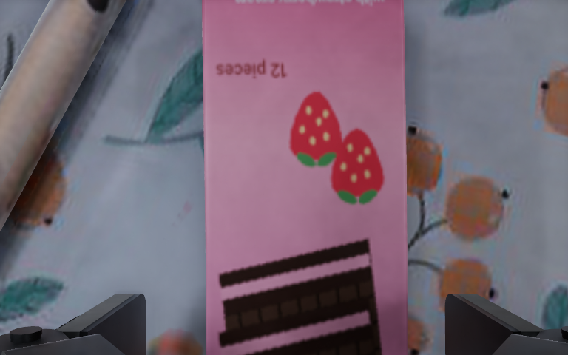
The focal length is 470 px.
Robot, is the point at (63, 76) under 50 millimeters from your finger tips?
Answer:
no
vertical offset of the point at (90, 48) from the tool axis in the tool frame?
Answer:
up by 84 millimeters
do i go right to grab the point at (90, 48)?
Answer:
no
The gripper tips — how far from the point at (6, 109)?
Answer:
108 millimeters
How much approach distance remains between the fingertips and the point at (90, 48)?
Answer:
17 millimeters
